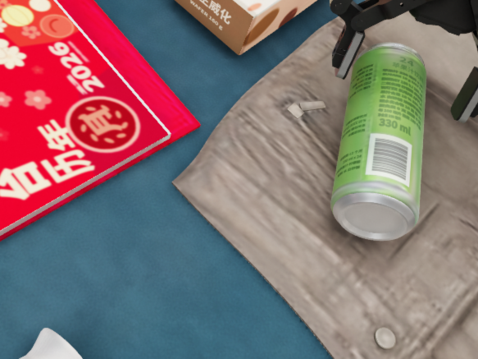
the green drink can real width ... 0.055 m
the green drink can major axis length ... 0.152 m
the green drink can z-depth ... 0.463 m
the red desk calendar distance from viewpoint ... 0.473 m
